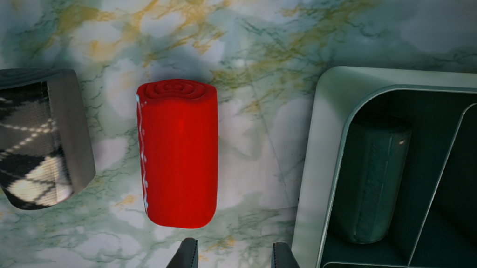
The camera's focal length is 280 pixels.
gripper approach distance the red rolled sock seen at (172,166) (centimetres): 7.2
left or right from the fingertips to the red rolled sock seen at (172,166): left
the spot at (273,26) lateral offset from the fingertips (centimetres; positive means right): 2.1
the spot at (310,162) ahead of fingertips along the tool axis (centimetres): 9.9
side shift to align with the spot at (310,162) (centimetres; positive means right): 4.9
